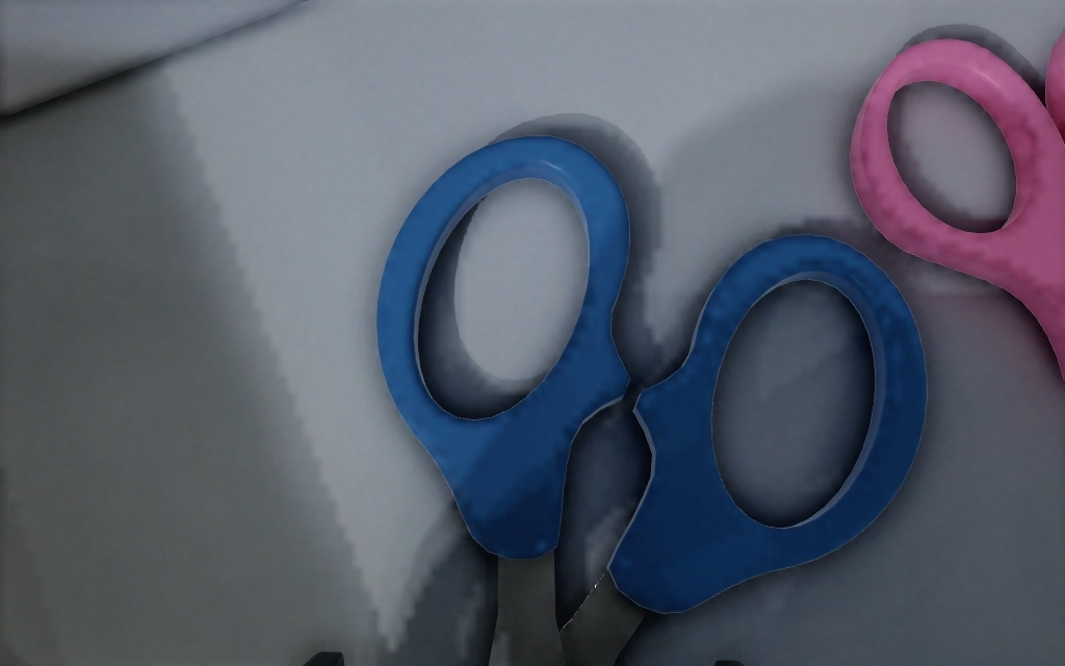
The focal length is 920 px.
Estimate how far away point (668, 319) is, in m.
0.131
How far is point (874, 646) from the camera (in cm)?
12.0
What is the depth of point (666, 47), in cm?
14.1
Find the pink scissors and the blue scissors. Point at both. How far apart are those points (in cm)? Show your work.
Pink scissors: pixel (1041, 223), depth ≈ 12.6 cm
Blue scissors: pixel (519, 517), depth ≈ 11.7 cm
Gap across the image ≈ 8.1 cm
Depth gap = 12.6 - 11.7 = 0.9 cm
Distance = √(gap across the image² + depth gap²) = √(8.1² + 0.9²) = 8.1 cm
